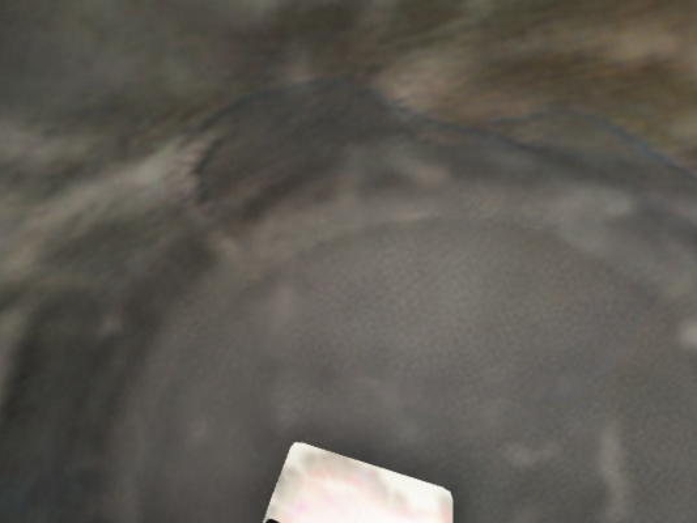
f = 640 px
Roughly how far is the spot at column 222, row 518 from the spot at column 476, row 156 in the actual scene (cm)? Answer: 8.4 centimetres
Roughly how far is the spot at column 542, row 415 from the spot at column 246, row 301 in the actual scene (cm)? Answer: 6.0 centimetres
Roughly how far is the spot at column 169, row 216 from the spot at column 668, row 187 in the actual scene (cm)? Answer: 8.2 centimetres
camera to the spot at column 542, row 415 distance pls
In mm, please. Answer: 123 millimetres
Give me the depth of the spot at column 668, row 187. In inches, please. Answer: 4.2 inches
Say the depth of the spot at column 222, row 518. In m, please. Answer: 0.126 metres
